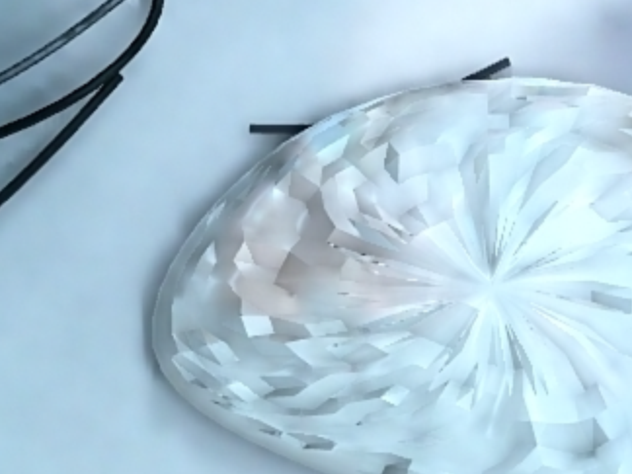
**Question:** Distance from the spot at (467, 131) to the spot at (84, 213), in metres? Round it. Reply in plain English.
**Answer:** Straight-line distance, the spot at (84, 213) to the spot at (467, 131): 0.2 m.

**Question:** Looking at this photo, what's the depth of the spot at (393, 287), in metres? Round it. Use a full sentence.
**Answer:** Judging by eye, the spot at (393, 287) is 2.1 m from the camera.

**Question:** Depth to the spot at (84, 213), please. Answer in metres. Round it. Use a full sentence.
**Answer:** The distance from the camera to the spot at (84, 213) comes out to 2.1 m.

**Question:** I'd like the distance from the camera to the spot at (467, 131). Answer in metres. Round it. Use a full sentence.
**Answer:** The distance from the camera to the spot at (467, 131) is 2.1 m.

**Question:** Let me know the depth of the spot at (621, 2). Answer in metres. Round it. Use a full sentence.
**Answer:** Along the camera's viewing axis, the spot at (621, 2) is 2.1 m out.

